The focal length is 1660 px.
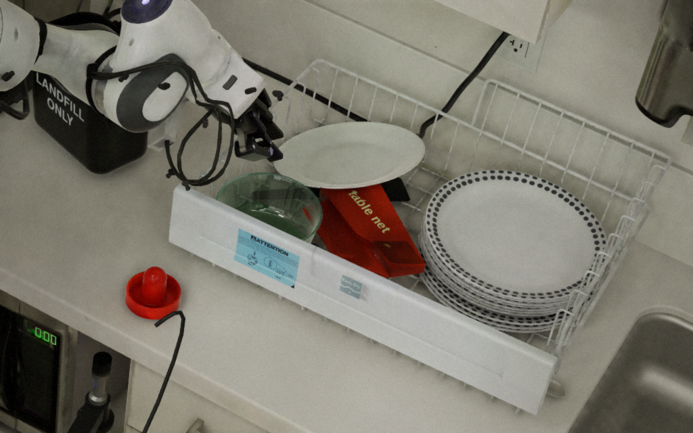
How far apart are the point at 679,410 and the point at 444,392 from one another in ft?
1.429

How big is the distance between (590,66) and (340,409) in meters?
0.626

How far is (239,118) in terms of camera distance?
2187 mm

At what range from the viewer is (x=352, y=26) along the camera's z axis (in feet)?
8.300

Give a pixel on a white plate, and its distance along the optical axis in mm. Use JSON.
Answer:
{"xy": [476, 216], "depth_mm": 2379}

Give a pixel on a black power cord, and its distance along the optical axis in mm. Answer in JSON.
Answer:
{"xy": [485, 59], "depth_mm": 2349}

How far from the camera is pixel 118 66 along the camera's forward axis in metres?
2.036

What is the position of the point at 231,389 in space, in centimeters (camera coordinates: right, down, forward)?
(-14.8, 22.4, 214.5)

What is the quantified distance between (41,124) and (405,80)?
0.551 metres

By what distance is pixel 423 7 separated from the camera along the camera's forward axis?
8.063 feet

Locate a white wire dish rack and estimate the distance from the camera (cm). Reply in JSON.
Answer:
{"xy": [375, 298], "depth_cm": 215.1}

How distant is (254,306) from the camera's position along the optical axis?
2.263m

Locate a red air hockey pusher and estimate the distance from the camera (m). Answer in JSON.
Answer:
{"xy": [153, 294], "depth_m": 2.210}

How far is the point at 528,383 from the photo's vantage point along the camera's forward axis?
6.923 feet

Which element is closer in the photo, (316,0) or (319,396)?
(319,396)

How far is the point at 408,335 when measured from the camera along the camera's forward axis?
7.093ft

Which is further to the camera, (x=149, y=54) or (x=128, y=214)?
(x=128, y=214)

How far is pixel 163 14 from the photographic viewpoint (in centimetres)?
201.5

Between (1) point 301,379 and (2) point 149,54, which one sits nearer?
(2) point 149,54

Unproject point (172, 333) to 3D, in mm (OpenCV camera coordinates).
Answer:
(-231, 155, 2202)

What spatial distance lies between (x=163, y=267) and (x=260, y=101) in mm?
268
